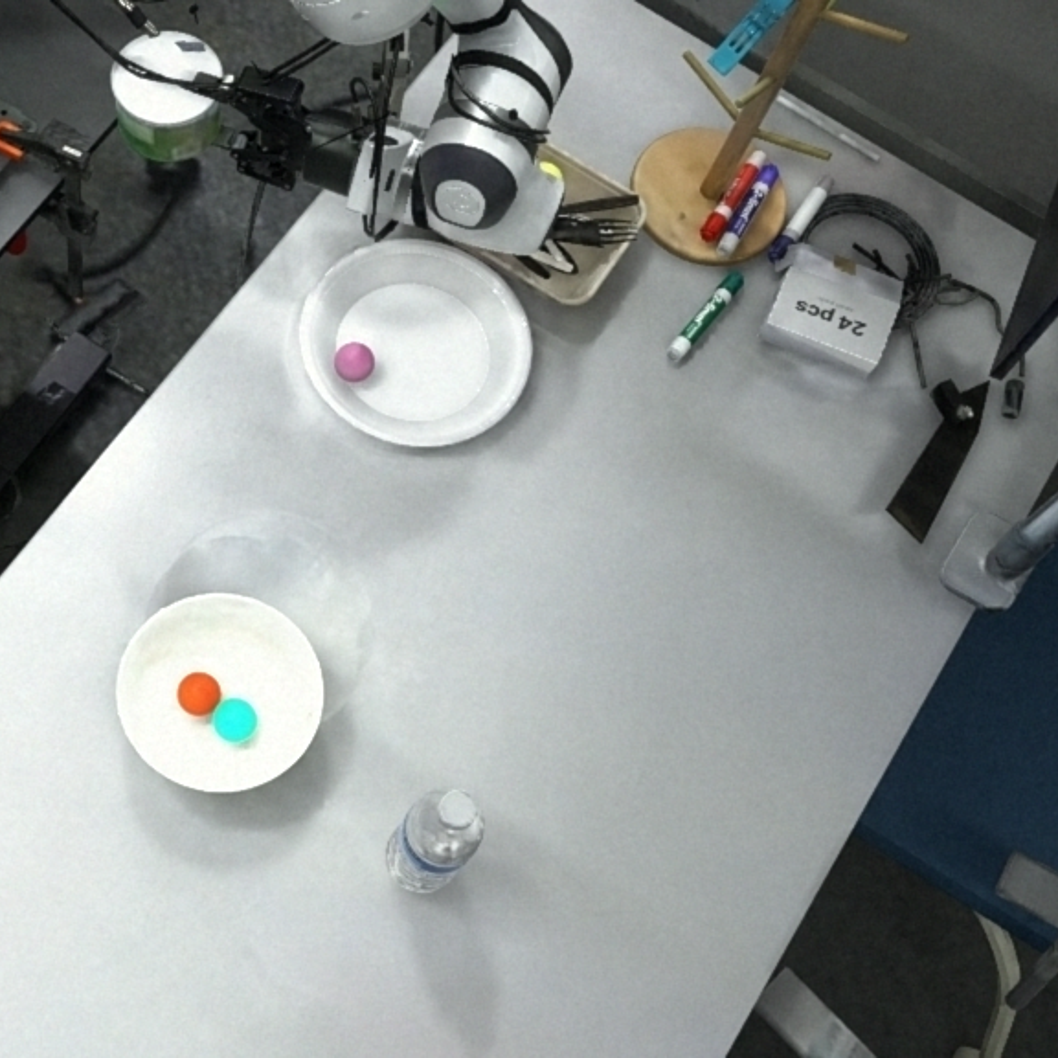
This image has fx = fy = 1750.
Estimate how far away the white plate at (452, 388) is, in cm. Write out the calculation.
True size ≈ 23.0 cm
Edges: (299, 342), (532, 342)
Apparent size = 532 − 299 = 233 px
Distance = focal length × true size ÷ apparent size = 1750 × 23.0 ÷ 233 = 172.7 cm
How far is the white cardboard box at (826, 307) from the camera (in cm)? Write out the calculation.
True size ≈ 12.0 cm
Edges: (777, 289), (890, 331)
Apparent size = √((890 − 777)² + (331 − 289)²) = 121 px
Distance = focal length × true size ÷ apparent size = 1750 × 12.0 ÷ 121 = 173.6 cm
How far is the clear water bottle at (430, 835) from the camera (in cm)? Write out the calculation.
True size ≈ 6.0 cm
Edges: (406, 813), (462, 865)
Apparent size = √((462 − 406)² + (865 − 813)²) = 76 px
Distance = focal length × true size ÷ apparent size = 1750 × 6.0 ÷ 76 = 138.2 cm
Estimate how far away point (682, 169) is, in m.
1.83
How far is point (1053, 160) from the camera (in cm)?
248.0
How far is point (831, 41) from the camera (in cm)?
255.0
